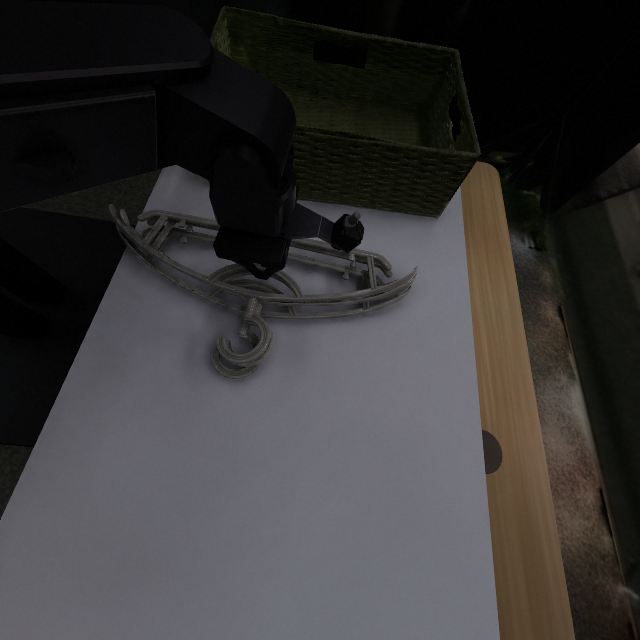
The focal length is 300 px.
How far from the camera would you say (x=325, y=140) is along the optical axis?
393mm

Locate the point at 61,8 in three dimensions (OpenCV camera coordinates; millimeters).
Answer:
(-127, -153, 148)

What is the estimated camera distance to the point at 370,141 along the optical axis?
0.389 m

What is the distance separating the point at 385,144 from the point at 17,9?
1.147ft

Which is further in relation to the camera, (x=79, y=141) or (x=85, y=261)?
(x=85, y=261)

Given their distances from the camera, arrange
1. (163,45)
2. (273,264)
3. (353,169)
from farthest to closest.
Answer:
(353,169) → (273,264) → (163,45)

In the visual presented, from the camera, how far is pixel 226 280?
0.393 metres

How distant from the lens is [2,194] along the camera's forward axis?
161 millimetres

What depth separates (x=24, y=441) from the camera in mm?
643

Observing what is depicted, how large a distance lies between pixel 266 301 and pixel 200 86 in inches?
9.17

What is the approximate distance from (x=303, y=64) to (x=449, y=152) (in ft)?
1.076

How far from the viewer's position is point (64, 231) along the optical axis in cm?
84.5

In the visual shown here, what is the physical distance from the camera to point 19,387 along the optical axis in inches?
26.82

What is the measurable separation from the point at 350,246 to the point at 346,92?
0.441 metres

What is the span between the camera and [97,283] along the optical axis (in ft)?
2.622

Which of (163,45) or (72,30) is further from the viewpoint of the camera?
(163,45)

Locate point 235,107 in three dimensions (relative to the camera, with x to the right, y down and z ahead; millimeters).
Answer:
(-54, -137, 194)
